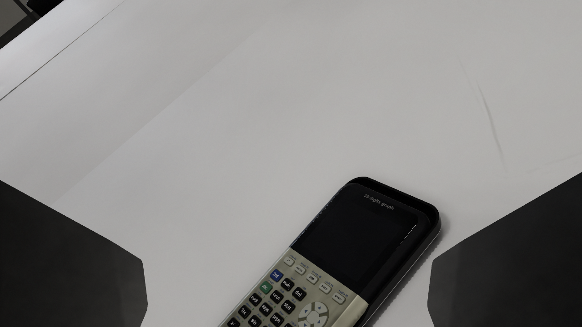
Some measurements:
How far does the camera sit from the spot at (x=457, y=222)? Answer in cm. Maybe 32.5 cm.
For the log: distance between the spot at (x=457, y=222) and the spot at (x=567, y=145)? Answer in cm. Just about 8.3 cm.
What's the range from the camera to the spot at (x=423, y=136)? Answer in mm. Somewhere near 396 mm.
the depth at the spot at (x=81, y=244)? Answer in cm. Roughly 7.4 cm.
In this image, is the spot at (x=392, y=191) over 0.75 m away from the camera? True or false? False
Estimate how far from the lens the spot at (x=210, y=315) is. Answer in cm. 38.4 cm, roughly.
